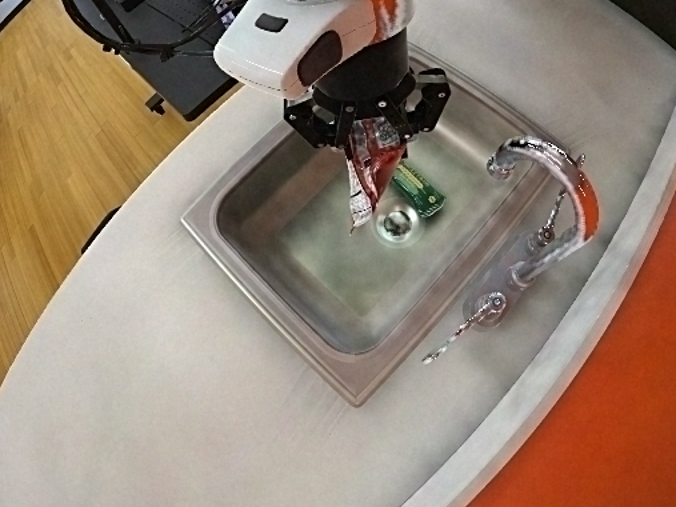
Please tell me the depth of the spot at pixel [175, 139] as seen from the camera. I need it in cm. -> Roughly 164.5 cm.
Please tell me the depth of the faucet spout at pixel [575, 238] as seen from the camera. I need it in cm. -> Roughly 24.3 cm.
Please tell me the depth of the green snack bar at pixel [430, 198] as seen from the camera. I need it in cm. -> Roughly 57.1 cm.
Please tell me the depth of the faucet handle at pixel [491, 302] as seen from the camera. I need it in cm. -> Roughly 36.4 cm.
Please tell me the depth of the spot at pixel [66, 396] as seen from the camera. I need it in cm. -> Roughly 46.7 cm.
